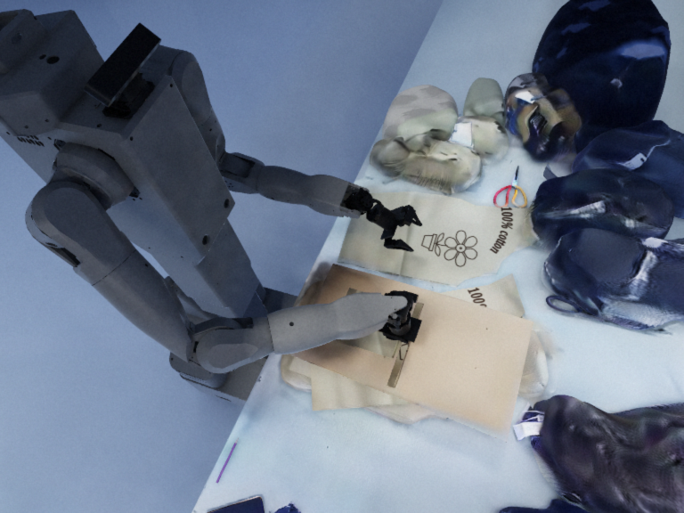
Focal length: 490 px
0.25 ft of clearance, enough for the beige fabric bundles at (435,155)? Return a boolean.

False

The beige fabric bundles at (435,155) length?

Approx. 1.3 ft.

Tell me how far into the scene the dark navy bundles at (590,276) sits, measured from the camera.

Approx. 4.5 ft.

